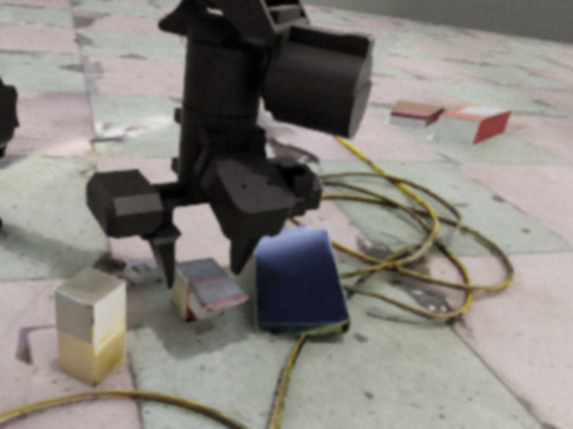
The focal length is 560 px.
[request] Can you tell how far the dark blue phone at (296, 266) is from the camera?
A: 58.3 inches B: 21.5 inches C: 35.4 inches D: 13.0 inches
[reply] B
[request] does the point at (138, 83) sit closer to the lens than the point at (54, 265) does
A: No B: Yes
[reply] A
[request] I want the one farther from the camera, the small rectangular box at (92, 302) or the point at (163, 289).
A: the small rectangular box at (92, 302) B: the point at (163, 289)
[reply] B
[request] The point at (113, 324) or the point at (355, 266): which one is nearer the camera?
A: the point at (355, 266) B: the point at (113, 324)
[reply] B
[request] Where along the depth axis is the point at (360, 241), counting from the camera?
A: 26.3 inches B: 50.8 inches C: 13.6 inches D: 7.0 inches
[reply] A
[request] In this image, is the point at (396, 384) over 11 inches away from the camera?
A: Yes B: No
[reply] A
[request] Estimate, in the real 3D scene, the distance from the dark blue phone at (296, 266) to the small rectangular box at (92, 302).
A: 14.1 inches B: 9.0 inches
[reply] B
